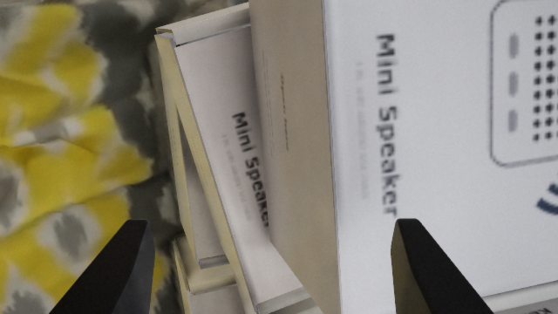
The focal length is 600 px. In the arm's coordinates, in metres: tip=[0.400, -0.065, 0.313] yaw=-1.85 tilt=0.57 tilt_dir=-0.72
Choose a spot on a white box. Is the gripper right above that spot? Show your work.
White box: at (224, 78)
Spot straight below the gripper: (157, 86)
Gap right in the picture ≈ 0.015 m
Gap up in the picture ≈ 0.020 m
Picture right, in the arm's axes = (cos(yaw), sin(yaw)) = (cos(-1.85), sin(-1.85)) = (-0.276, -0.961)
Picture up, in the arm's axes = (-sin(yaw), cos(yaw)) = (0.961, -0.276)
Move = gap right * picture right + gap up * picture up = 0.015 * (-0.276, -0.961) + 0.020 * (0.961, -0.276) = (0.015, -0.020) m
New position = tip + move = (0.400, -0.065) + (0.015, -0.020) = (0.415, -0.085) m
Length of the move = sqrt(0.015^2 + (-0.020)^2) = 0.025 m
Lined up (within 0.02 m)? 0.025 >= 0.02, so no
